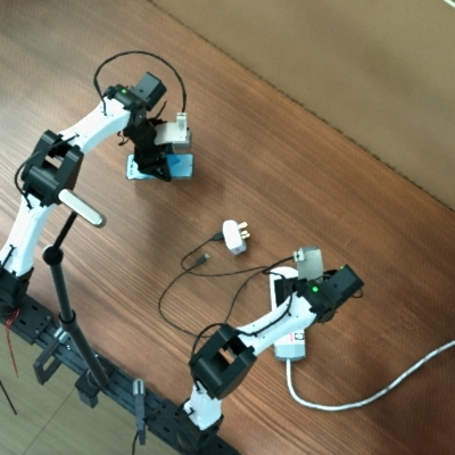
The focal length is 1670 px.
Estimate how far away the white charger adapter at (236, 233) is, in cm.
365.3
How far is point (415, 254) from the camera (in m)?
3.725
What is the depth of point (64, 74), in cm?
380.4
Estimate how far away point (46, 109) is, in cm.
376.8
